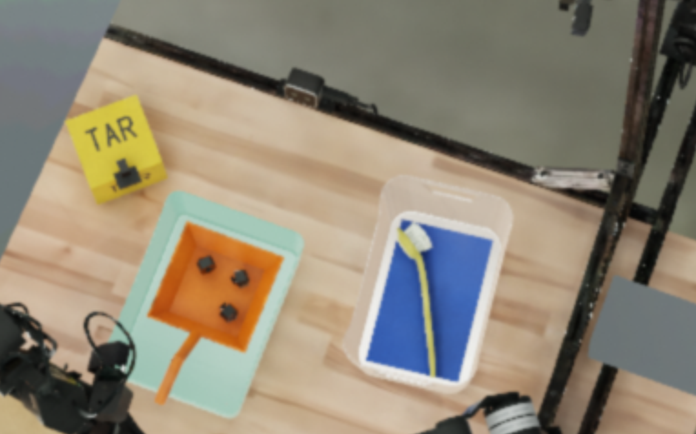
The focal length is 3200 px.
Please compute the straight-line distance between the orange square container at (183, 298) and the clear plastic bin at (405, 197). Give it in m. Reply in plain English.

0.31 m or so.

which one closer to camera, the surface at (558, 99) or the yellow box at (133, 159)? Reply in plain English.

It looks like the yellow box at (133, 159) is nearer.

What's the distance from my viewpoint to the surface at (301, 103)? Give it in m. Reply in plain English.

The depth is 4.12 m.

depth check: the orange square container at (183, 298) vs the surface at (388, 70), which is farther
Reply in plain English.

The surface at (388, 70), I'd say.

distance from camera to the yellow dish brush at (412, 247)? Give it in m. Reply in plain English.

Somewhere near 4.03 m.

